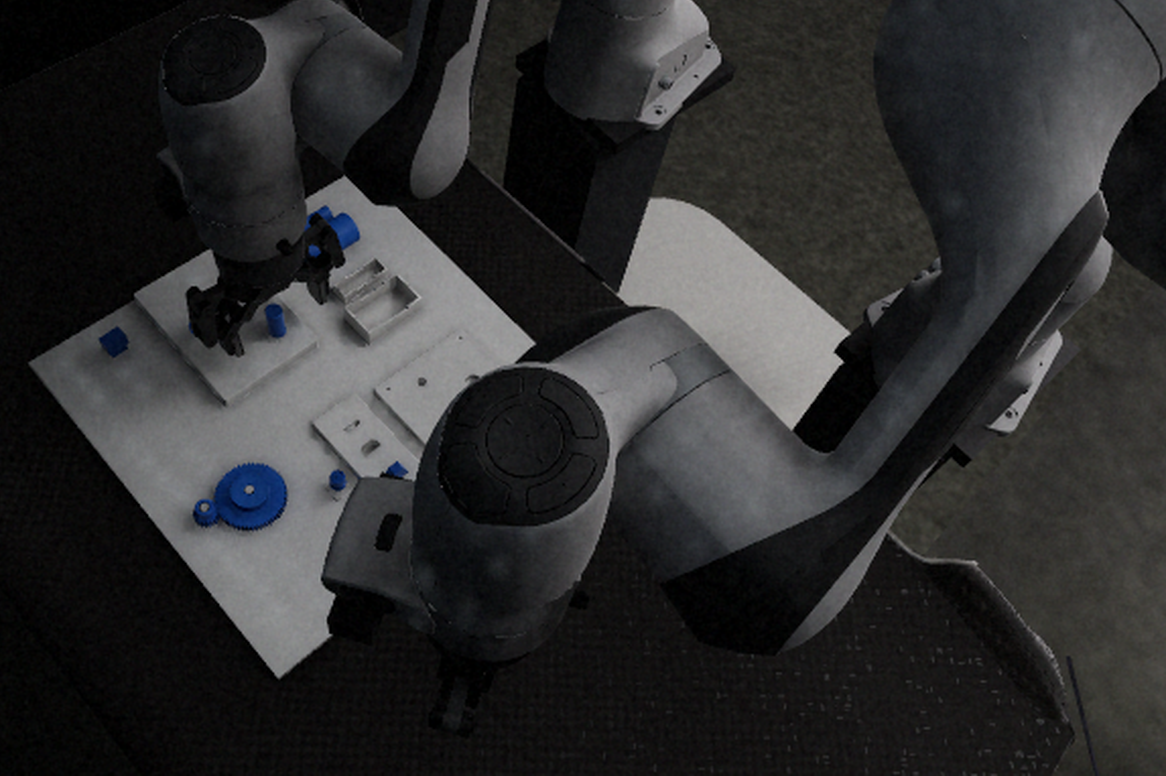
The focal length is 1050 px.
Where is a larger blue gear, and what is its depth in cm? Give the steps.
Location: (226, 494)
Edges: (219, 508), (286, 485)
Apparent size = √((286 - 219)² + (508 - 485)²) = 71 px
Actual size ≈ 5.9 cm
Distance = focal length × actual size / apparent size = 1050 × 5.9 / 71 = 87.3 cm
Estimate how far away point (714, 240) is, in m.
1.78
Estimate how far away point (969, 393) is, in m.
0.43
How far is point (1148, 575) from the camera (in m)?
1.89
